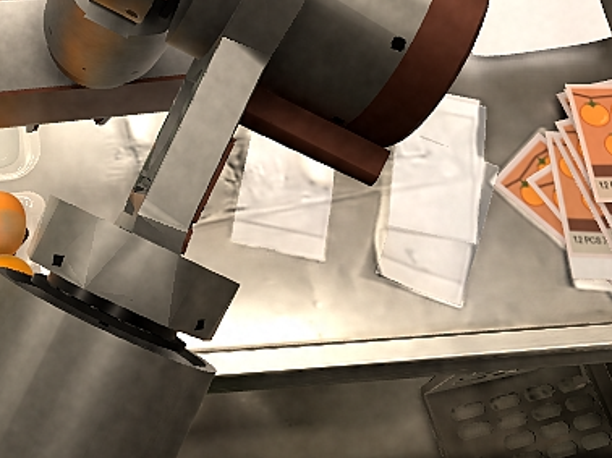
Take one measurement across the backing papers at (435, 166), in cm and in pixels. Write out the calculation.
Physical size ≈ 6.6 cm
Edges: (393, 162), (482, 171)
Size in the image = √((482 − 393)² + (171 − 162)²) = 89 px
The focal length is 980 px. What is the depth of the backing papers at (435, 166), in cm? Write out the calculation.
Depth = focal length × physical size / size in the image = 980 × 6.6 / 89 = 72.7 cm
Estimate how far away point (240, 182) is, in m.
0.687
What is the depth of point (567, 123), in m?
0.730
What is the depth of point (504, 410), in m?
1.465
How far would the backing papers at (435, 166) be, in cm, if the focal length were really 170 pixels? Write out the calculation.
Depth = focal length × physical size / size in the image = 170 × 6.6 / 89 = 12.6 cm
